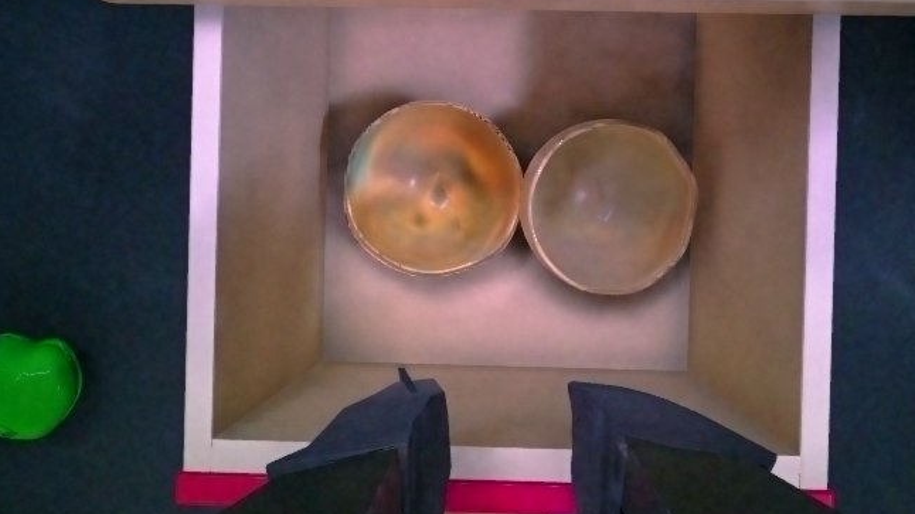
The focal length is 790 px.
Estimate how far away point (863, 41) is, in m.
0.235
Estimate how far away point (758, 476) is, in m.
0.072
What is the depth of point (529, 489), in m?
0.136
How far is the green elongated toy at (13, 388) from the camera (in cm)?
21.3
